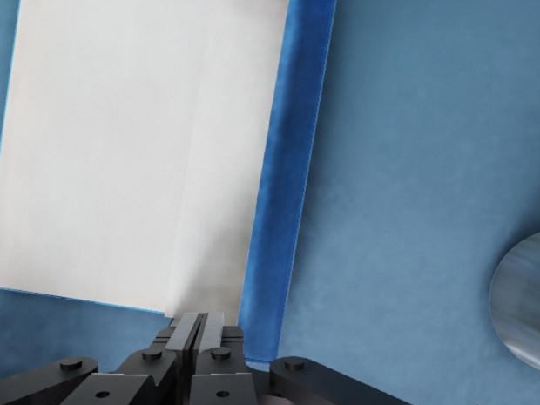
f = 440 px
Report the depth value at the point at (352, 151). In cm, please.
20.9
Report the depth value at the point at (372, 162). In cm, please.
20.9
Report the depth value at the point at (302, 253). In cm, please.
21.0
